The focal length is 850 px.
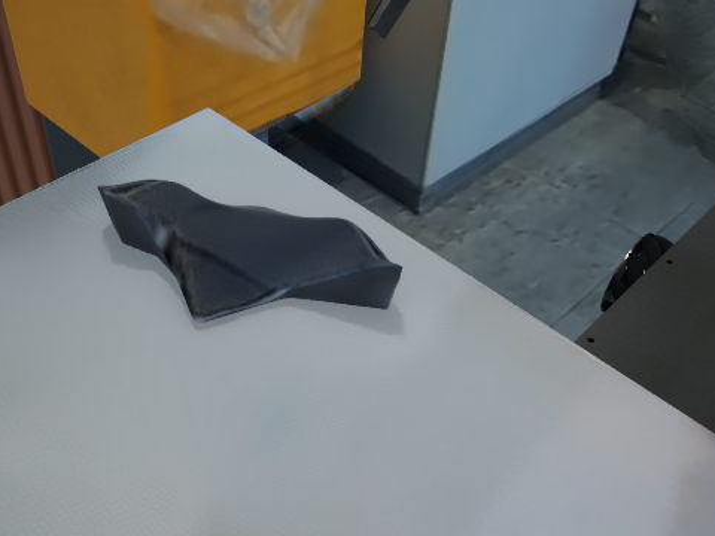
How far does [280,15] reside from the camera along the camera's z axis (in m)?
1.422

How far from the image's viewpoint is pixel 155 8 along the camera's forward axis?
4.001 feet

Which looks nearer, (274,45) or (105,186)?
(105,186)

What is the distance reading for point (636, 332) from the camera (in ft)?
3.929

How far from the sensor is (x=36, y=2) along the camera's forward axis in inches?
52.67

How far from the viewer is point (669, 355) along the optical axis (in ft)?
3.842

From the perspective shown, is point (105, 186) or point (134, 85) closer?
point (105, 186)

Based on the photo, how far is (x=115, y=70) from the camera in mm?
1268

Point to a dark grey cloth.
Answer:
(289, 255)

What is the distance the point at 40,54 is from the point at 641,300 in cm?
104.2

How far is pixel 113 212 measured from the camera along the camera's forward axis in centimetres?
49.5

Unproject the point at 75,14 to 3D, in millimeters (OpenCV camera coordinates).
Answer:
(-422, -379, 1269)

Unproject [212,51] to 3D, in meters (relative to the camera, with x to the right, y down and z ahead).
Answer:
(-0.230, -0.344, 1.347)

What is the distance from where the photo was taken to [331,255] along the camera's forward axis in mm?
476

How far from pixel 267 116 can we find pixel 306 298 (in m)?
1.092

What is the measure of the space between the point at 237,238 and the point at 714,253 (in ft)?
3.447

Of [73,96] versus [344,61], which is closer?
[73,96]

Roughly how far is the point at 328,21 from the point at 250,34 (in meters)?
0.188
